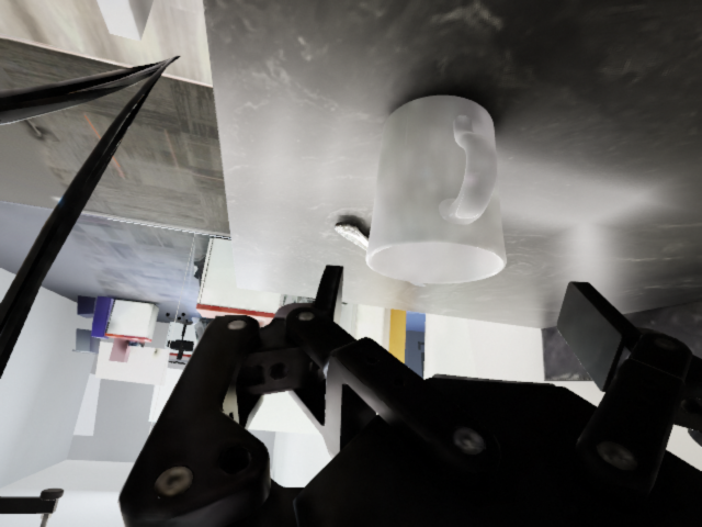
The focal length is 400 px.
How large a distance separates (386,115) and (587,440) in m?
0.197

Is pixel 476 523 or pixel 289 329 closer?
pixel 476 523

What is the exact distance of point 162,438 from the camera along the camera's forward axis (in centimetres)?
7.3

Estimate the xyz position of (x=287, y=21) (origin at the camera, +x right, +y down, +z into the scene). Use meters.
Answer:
(-0.028, -0.106, 0.175)

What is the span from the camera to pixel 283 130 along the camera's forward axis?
0.250m

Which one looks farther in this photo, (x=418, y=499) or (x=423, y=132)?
(x=423, y=132)

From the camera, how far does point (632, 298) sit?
0.541m

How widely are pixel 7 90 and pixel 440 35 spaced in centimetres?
15.8

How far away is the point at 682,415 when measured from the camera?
0.354 ft

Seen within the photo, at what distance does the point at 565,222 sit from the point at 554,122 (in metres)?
0.143

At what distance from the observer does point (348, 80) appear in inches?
8.08

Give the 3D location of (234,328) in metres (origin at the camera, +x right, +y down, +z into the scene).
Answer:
(-0.031, 0.018, 0.107)

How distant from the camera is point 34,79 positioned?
4.927ft

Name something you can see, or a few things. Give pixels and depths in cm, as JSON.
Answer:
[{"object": "knife", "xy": [346, 227], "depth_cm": 36.9}, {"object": "white mug", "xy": [431, 141], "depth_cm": 19.7}]

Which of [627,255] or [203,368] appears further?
[627,255]

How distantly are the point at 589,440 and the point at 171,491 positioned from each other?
7.2 centimetres

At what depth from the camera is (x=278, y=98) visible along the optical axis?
0.222m

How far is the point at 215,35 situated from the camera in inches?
7.29
